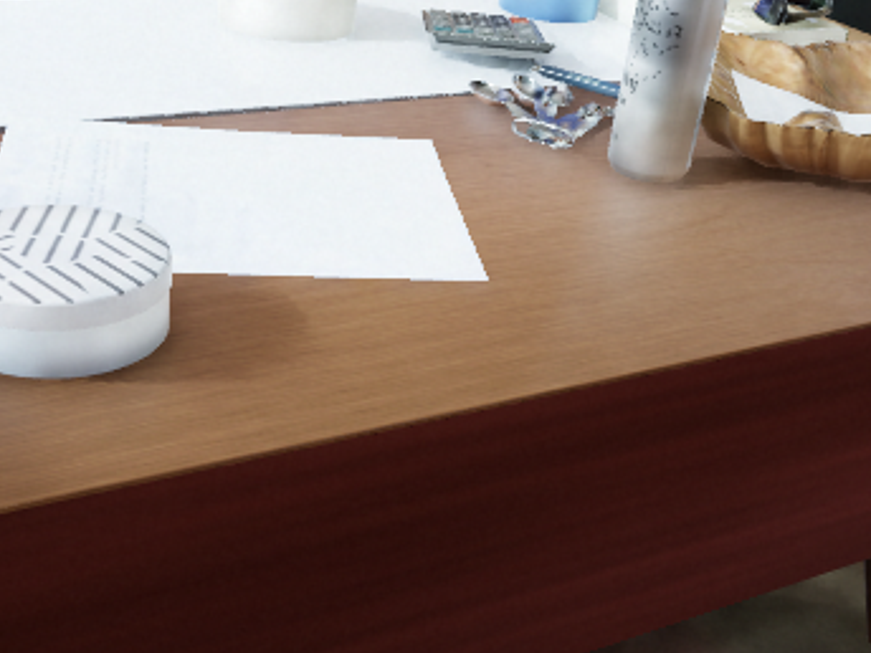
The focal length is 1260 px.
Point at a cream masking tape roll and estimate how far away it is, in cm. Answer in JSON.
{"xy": [284, 8], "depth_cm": 101.2}
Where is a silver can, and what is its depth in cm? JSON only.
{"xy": [664, 59], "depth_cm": 80.0}
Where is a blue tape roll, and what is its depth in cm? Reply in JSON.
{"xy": [565, 3], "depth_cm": 115.8}
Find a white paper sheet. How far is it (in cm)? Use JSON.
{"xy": [348, 203], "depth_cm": 76.8}
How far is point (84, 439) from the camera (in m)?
0.532
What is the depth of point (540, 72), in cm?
101.6
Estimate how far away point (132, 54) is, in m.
0.958
